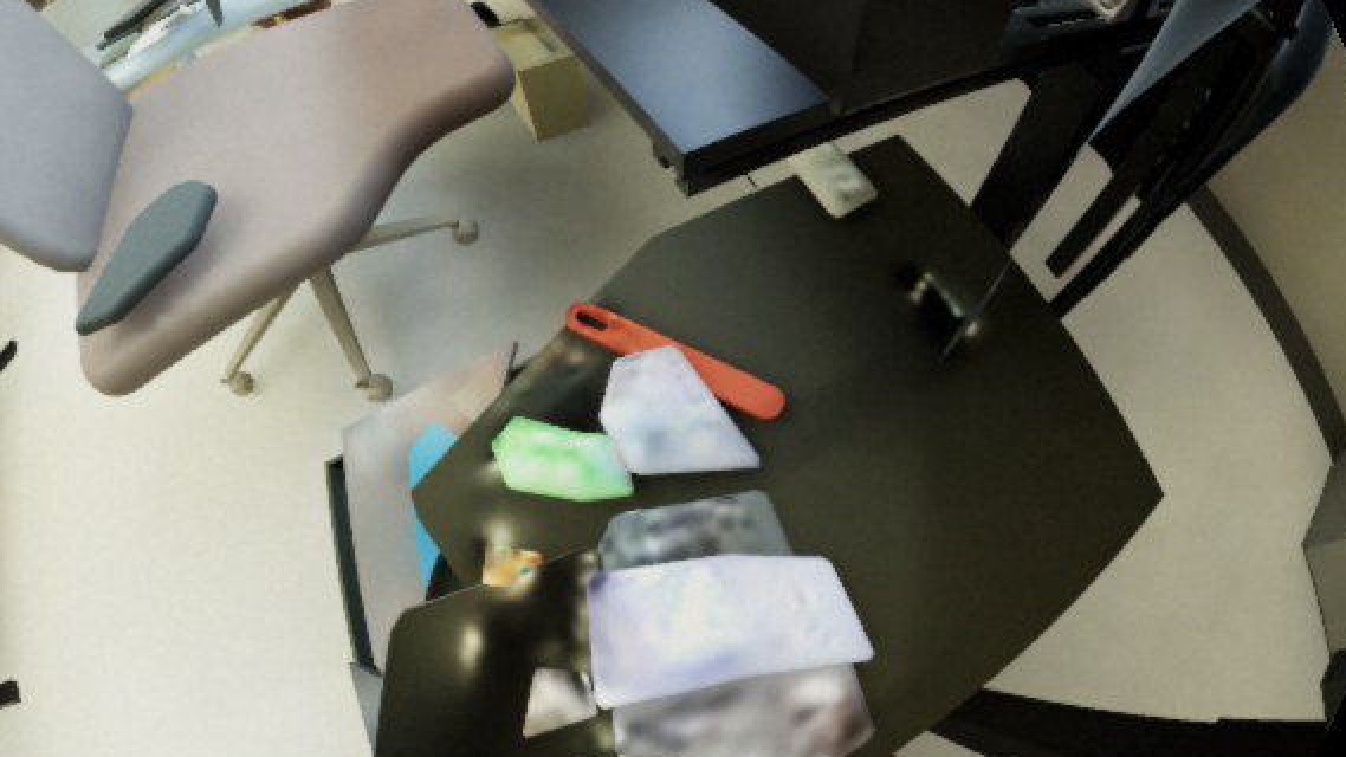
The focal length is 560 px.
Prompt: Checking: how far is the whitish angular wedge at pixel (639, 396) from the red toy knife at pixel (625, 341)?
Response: 55 millimeters

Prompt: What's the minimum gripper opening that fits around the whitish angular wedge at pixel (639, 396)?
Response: 72 millimeters

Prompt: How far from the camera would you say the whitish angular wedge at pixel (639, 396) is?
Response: 352 millimeters

